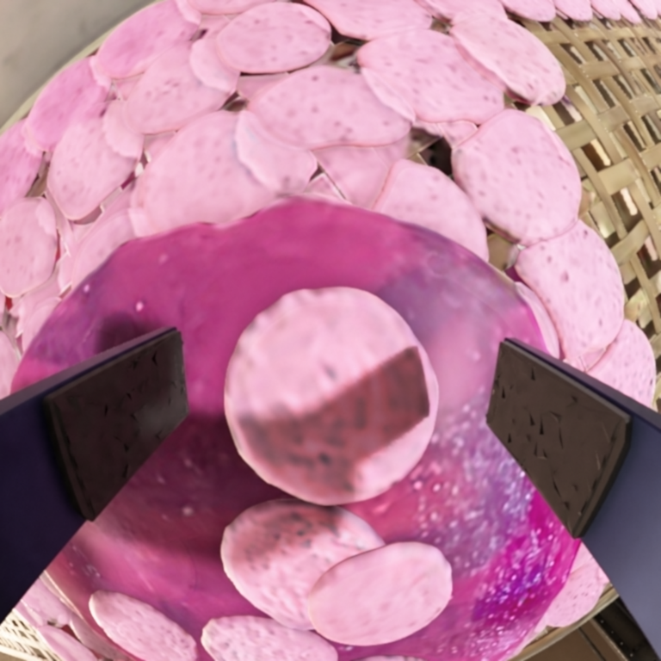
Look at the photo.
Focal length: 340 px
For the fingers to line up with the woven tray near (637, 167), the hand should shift 21.0 centimetres to the right.
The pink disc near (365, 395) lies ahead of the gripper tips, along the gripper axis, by 2.8 centimetres.
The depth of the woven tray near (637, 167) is 14.7 centimetres.
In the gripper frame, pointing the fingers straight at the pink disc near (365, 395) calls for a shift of 0.9 centimetres to the right and 1.6 centimetres down.
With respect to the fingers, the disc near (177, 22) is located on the left.
